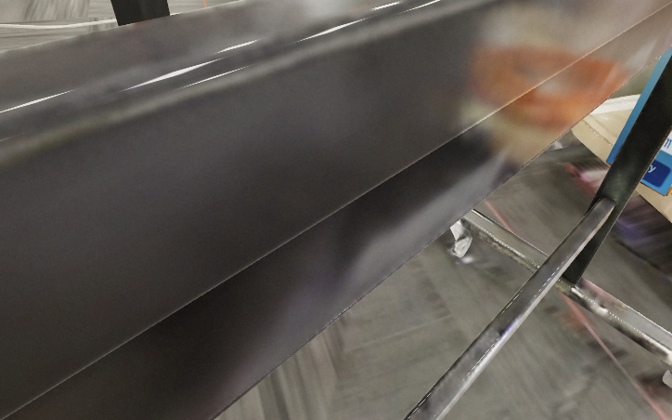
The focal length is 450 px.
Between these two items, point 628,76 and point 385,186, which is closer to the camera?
point 385,186

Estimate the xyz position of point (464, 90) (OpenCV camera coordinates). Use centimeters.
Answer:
(3.0, -2.8, 10.1)

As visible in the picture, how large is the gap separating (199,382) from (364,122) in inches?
2.85

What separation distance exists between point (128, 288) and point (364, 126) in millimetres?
45

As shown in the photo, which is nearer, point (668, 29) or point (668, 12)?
point (668, 12)

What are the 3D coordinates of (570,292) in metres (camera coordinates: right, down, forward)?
(0.376, 0.132, 0.687)

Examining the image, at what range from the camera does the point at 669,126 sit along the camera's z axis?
482mm

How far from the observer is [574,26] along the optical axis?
128mm

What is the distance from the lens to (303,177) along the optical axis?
78mm

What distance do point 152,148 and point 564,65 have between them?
135mm

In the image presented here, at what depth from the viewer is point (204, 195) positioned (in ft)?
0.213

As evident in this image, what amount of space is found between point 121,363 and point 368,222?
0.066 metres

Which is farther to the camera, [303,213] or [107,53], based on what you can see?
[303,213]

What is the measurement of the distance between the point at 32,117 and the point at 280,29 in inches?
1.25

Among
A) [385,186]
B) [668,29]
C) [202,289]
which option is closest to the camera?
[202,289]

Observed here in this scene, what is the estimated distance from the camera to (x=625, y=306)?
66.2 centimetres

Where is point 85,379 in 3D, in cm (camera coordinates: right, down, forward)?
(-4.3, 2.9, 8.4)

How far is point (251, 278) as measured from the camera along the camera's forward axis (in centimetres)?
10.1

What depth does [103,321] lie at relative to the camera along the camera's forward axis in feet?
0.213

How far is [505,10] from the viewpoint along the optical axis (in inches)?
3.72

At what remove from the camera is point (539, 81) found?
13.2 cm

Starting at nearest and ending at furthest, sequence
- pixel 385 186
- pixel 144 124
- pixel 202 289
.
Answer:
1. pixel 144 124
2. pixel 202 289
3. pixel 385 186
